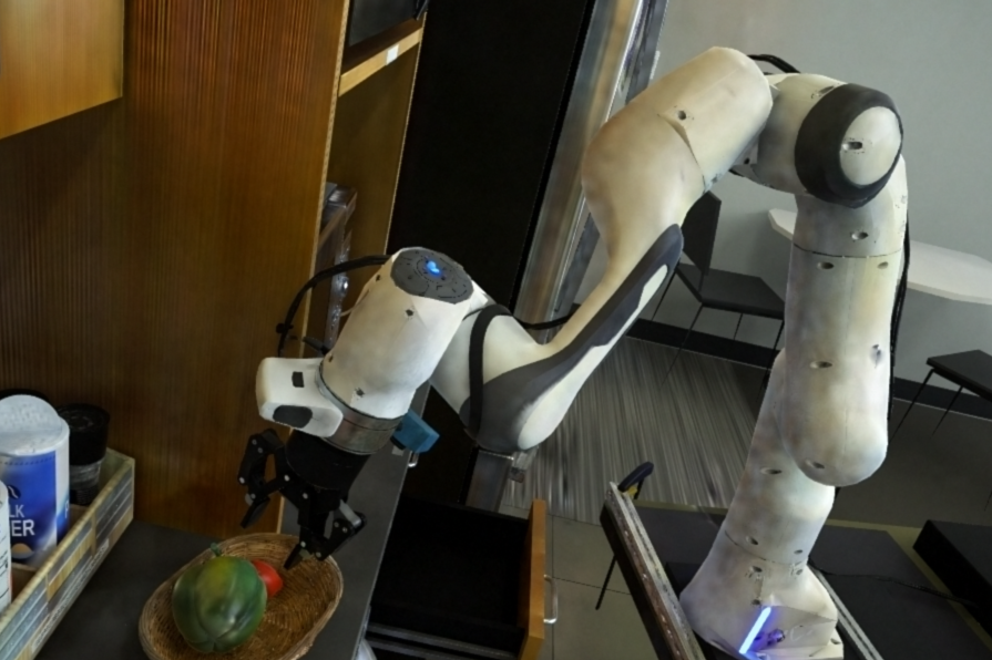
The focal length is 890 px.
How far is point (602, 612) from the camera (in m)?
2.418
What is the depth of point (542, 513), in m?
1.289
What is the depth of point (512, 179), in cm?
141.7
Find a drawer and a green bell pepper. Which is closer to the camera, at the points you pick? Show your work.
Drawer: at (452, 556), depth: about 128.6 cm
Green bell pepper: at (215, 608), depth: about 81.3 cm
Depths: 81.3 < 128.6
Closer to the camera: green bell pepper
